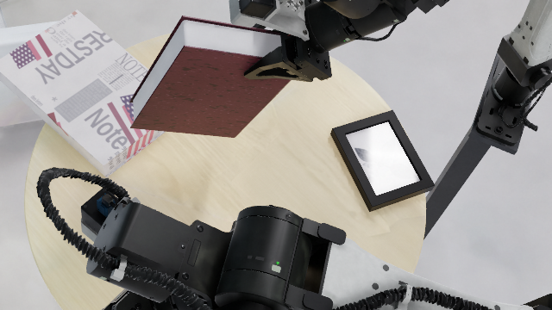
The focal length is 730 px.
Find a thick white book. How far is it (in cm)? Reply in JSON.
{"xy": [99, 120], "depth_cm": 110.5}
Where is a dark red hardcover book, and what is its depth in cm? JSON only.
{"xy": [203, 68], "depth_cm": 86.8}
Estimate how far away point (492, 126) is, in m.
1.196
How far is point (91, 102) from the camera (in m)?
1.120
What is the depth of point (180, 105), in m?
0.953
